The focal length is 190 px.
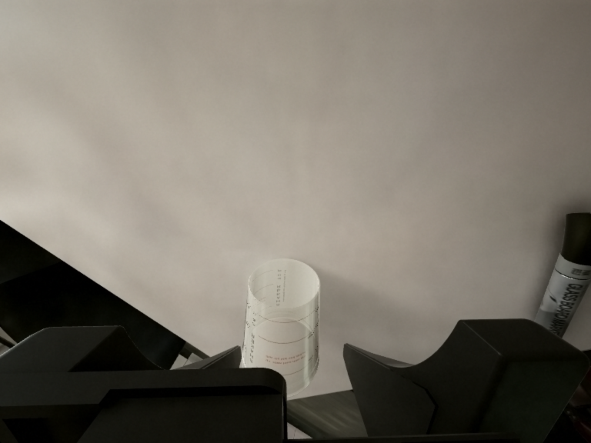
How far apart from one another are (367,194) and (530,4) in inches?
4.66

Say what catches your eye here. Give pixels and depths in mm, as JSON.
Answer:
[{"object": "clear cup", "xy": [289, 298], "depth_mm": 164}]

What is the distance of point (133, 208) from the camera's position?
24.5 centimetres

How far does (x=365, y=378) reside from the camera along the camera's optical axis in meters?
0.102

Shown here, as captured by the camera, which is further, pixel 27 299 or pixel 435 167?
pixel 27 299

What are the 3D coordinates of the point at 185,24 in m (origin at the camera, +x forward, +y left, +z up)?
(0.134, 0.076, 0.136)

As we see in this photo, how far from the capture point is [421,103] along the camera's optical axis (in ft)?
0.399

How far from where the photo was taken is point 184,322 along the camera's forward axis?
37.5cm

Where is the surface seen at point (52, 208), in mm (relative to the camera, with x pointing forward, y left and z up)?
(295, 371, 21)

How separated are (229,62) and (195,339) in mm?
475

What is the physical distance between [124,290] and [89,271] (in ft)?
0.249

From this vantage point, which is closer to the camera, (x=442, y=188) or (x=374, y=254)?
(x=442, y=188)

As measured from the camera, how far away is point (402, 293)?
0.200 meters

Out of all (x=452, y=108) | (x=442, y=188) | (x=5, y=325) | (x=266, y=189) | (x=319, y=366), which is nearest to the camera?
(x=452, y=108)

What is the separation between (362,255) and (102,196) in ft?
1.076

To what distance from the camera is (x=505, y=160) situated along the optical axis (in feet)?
0.409

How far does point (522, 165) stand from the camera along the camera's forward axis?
124mm

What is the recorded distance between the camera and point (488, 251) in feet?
0.513
